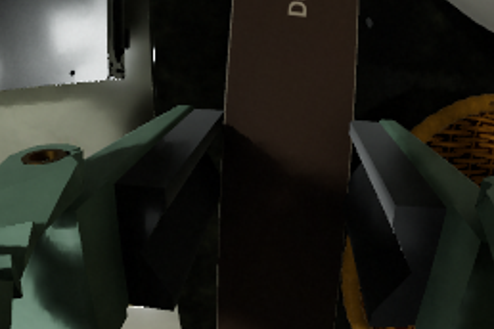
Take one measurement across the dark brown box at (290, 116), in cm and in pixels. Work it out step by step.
Physical size ≈ 3.0 cm
Opposite edges: (224, 112), (350, 120)
Size in the image = sqrt((350 - 224)^2 + (120 - 112)^2) = 126 px
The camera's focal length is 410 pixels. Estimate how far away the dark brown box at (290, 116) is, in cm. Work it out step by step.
Distance from the camera = focal length * physical size / size in the image = 410 * 3.0 / 126 = 9.8 cm
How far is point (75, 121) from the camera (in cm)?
93.6
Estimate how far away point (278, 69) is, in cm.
9.4
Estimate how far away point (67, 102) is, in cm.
92.3
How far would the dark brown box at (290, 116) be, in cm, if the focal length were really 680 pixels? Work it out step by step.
Distance from the camera = focal length * physical size / size in the image = 680 * 3.0 / 126 = 16.2 cm
